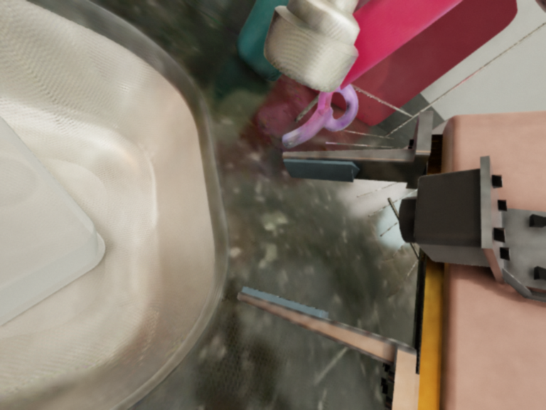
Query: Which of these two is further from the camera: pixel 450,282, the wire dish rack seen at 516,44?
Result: the wire dish rack seen at 516,44
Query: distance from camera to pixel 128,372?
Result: 15.8cm
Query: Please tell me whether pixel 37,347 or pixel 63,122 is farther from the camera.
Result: pixel 63,122
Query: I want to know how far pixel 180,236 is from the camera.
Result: 23.8cm
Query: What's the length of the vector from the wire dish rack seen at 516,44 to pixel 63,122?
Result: 77.5cm
